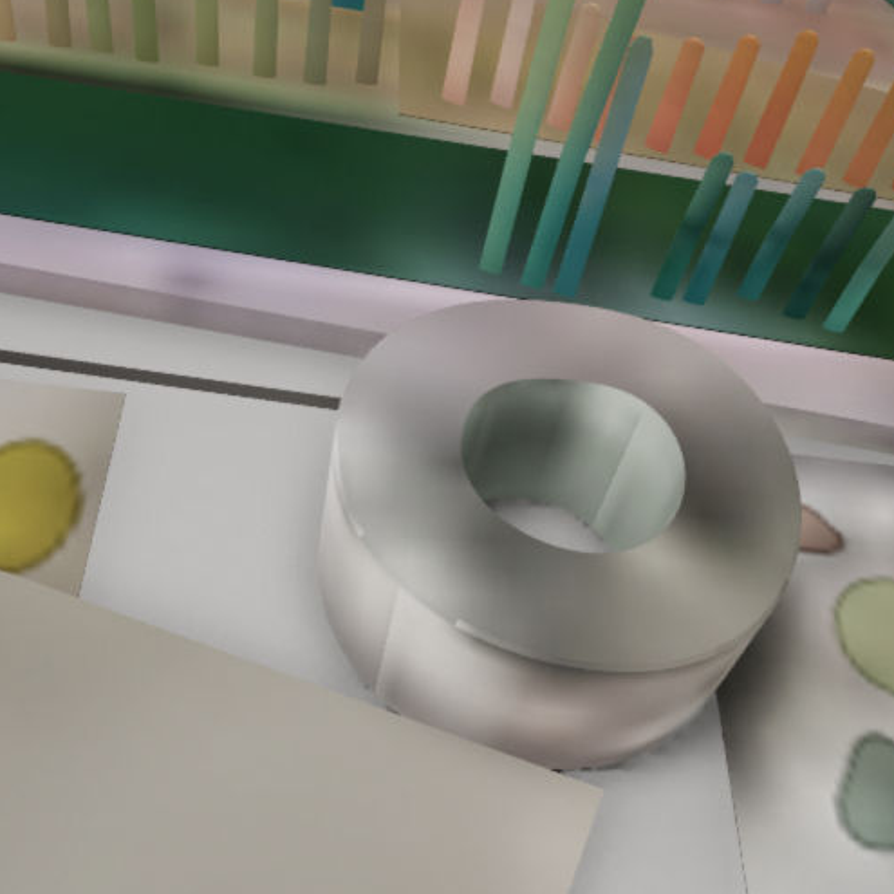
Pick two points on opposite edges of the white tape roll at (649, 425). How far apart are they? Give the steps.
Physical size ≈ 6.1 cm
Opposite edges: (332, 448), (774, 608)
Size in pixels = √((774 − 332)² + (608 − 448)²) = 470 px
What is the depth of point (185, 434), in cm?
18.8
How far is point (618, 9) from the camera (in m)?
0.170
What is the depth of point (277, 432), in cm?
19.2
